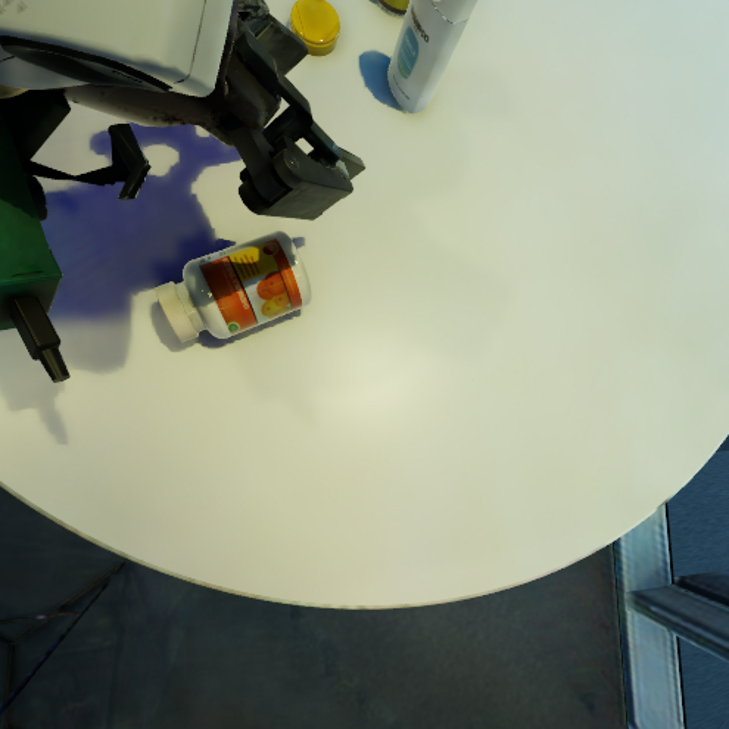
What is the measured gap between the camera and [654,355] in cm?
43.7

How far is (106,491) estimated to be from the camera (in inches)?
13.27

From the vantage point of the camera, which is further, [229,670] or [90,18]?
[229,670]

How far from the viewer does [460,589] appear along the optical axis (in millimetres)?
373

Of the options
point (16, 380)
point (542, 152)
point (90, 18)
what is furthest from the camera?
point (542, 152)

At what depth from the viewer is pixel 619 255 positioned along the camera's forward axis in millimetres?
444

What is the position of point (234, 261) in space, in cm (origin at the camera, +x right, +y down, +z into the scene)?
(-8.4, -6.7, 32.1)

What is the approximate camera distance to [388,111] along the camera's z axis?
418 mm

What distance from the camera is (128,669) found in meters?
1.248

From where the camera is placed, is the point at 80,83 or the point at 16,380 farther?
the point at 16,380

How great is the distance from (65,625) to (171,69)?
1.535 m

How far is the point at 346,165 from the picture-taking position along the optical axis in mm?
271

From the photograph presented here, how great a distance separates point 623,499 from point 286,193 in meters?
0.389

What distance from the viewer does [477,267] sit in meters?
0.414

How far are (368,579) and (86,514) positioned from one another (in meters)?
0.206

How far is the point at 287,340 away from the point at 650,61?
1.532ft

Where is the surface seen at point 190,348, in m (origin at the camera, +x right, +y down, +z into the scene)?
(-0.128, -0.011, 0.361)

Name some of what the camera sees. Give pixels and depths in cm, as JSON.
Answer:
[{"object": "white pill bottle", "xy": [223, 286], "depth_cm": 31.5}]
